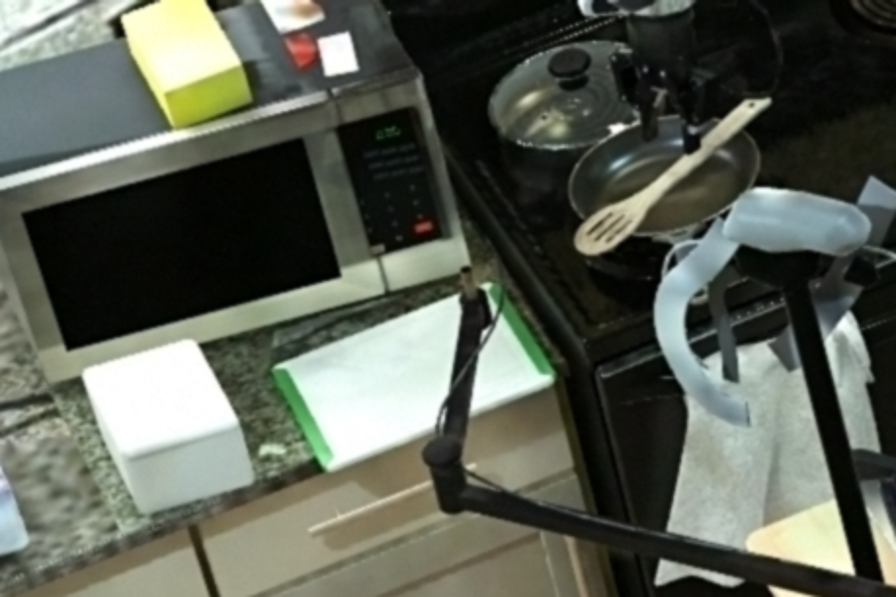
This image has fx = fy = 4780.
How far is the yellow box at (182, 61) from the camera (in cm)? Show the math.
True span: about 10.3 cm
Edges: (146, 79), (227, 39)
Apparent span = sqrt((227 - 146)^2 + (79 - 39)^2) = 90 px
Depth = focal length * true span / apparent span = 4780 * 10.3 / 90 = 547.0 cm
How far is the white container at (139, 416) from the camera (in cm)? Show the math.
True span: about 18.1 cm
Edges: (144, 351), (194, 501)
Apparent span = sqrt((194 - 144)^2 + (501 - 351)^2) = 158 px
Depth = focal length * true span / apparent span = 4780 * 18.1 / 158 = 547.6 cm
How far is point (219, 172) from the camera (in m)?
5.262
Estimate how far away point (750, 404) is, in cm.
522.7
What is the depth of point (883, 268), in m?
5.256
